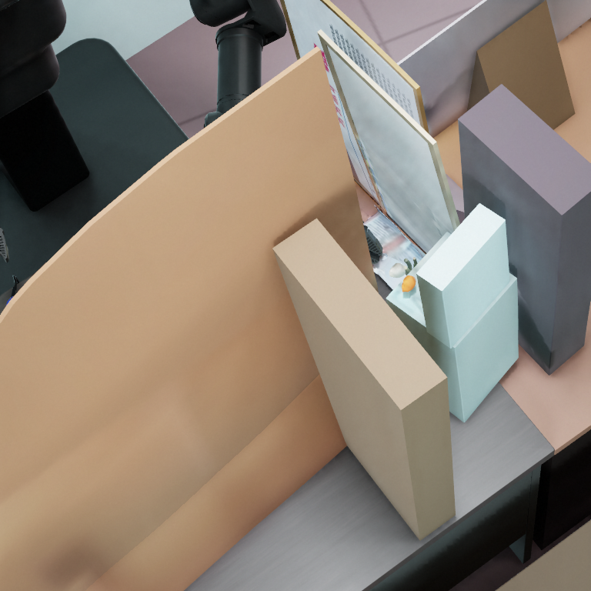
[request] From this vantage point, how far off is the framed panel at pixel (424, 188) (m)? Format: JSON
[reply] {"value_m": 2.21}
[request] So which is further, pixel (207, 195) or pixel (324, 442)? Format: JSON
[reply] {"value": "pixel (324, 442)"}
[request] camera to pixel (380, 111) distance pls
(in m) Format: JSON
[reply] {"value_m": 2.09}
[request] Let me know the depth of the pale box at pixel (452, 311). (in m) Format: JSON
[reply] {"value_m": 2.08}
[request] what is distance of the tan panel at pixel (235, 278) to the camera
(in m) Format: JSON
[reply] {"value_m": 1.90}
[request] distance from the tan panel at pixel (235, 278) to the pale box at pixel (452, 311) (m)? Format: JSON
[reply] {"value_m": 0.35}
